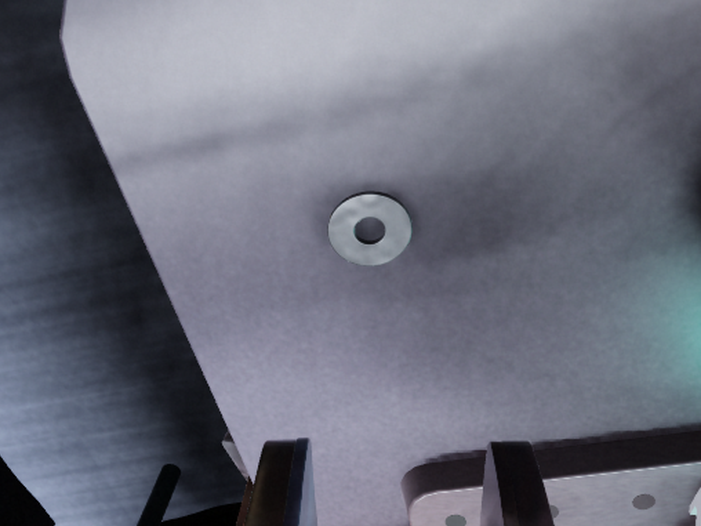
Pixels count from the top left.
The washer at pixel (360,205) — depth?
~15.8 centimetres

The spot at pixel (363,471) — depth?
~20.3 centimetres

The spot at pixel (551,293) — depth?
~16.8 centimetres

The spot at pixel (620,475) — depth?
~17.8 centimetres

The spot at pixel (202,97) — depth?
~15.2 centimetres

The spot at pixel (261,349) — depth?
~18.4 centimetres

